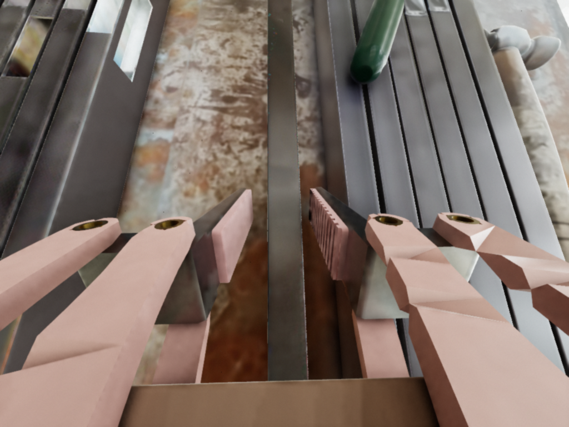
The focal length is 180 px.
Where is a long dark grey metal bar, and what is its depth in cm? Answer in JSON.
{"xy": [287, 354], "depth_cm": 8.2}
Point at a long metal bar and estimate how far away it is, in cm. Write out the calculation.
Location: (403, 56)
Edges: (399, 123), (427, 118)
Size in the image = √((427 − 399)² + (123 − 118)²) = 28 px
Physical size ≈ 1.9 cm
Depth = focal length × physical size / size in the image = 180 × 1.9 / 28 = 12.2 cm
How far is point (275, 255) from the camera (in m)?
0.09
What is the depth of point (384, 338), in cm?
4.4
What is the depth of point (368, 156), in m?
0.11
